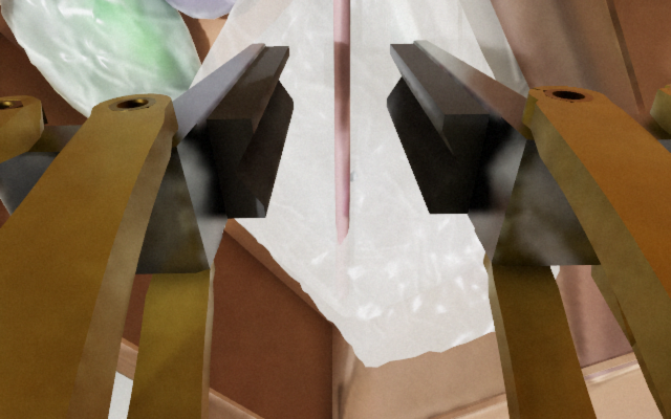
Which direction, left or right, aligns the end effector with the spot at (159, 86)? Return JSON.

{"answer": "left"}

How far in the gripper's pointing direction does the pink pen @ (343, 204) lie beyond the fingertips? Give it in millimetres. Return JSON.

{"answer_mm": 38}

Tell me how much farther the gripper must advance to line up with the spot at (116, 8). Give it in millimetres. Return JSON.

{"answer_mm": 40}

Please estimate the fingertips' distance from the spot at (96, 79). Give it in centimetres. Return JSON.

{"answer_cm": 11}

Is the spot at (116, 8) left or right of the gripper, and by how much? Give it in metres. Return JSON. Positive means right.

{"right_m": -0.09}

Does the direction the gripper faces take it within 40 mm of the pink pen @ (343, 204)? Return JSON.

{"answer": false}

